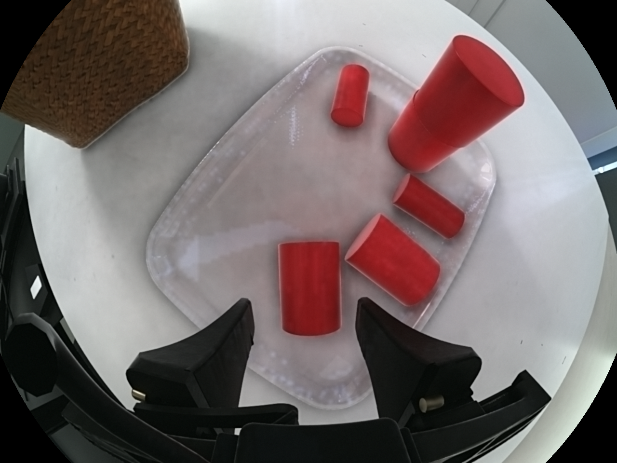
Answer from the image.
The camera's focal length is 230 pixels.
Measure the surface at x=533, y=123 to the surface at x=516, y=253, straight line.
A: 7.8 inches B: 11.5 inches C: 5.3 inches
A
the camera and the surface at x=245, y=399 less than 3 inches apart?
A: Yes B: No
B
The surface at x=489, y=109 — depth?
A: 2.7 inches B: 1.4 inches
A
